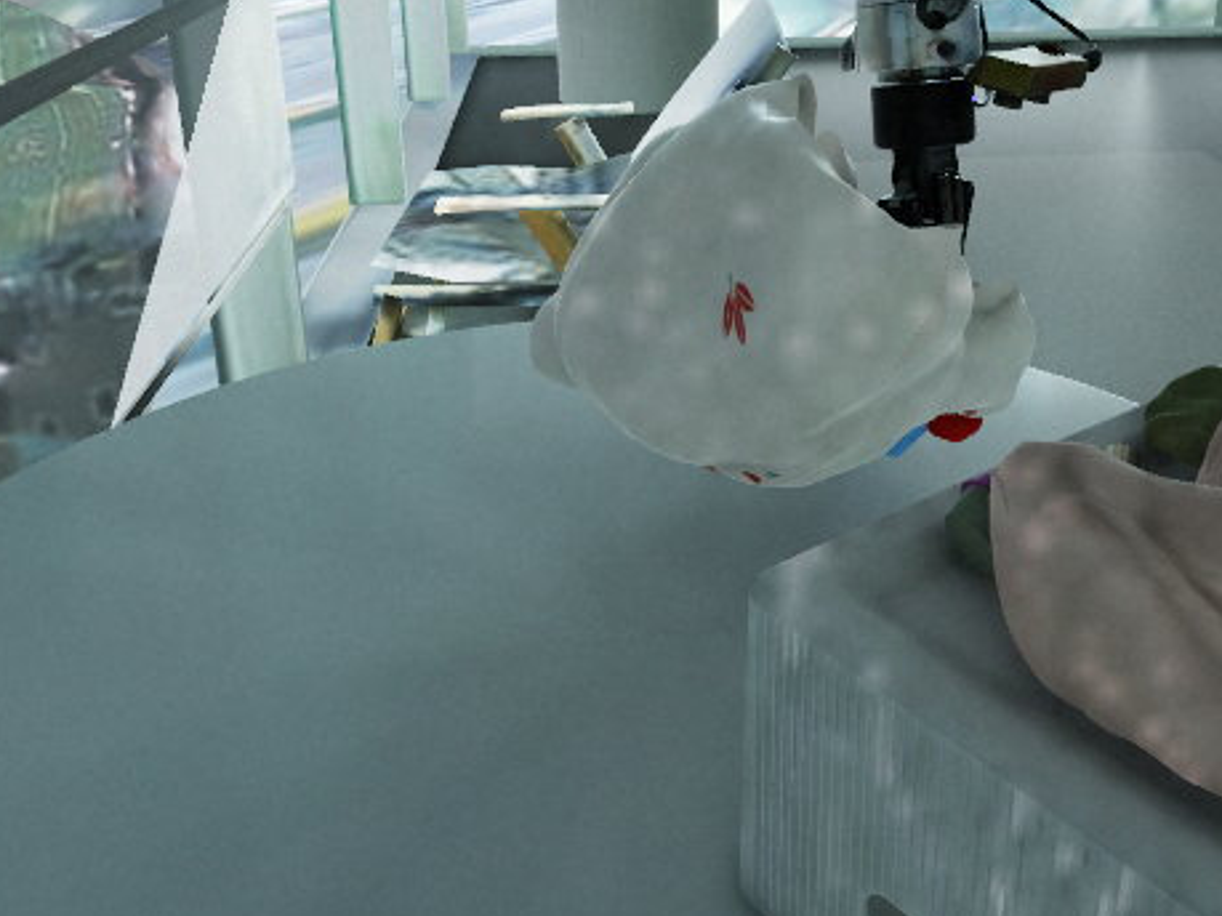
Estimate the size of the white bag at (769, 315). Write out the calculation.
Real span: about 25.5 cm
Endpoints: (623, 175), (899, 441)
Span in the image = sqrt((899 - 623)^2 + (441 - 175)^2) = 383 px
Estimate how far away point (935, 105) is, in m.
0.895
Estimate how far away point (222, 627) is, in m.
0.763
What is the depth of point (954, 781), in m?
0.435
